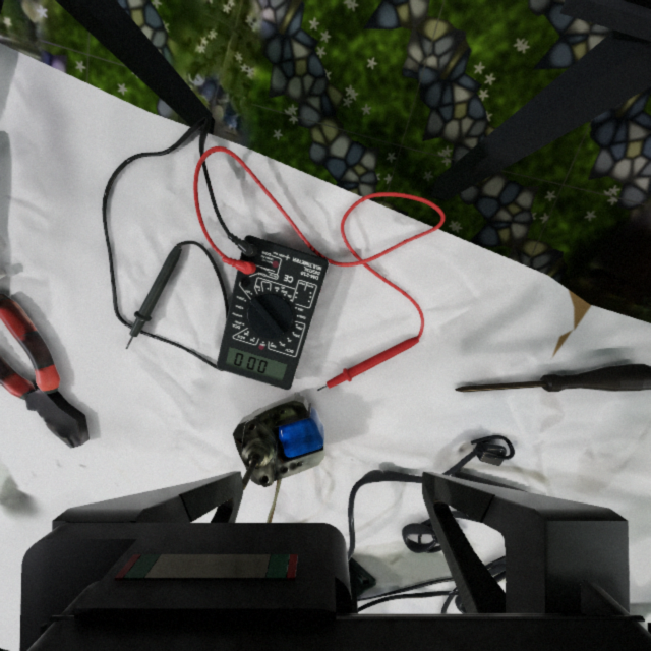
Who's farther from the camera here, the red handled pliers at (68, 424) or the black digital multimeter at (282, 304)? the red handled pliers
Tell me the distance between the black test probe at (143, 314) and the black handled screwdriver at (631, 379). 43.0 centimeters
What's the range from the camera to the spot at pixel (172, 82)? 50.1 centimeters
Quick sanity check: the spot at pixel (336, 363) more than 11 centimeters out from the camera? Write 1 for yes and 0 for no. 1
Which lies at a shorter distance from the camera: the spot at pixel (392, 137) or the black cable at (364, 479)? the black cable at (364, 479)
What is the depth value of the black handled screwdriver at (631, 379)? 22.5 centimeters
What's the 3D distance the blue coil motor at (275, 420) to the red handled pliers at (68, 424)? 22.1 centimeters
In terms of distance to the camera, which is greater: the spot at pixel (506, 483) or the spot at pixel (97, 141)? the spot at pixel (506, 483)
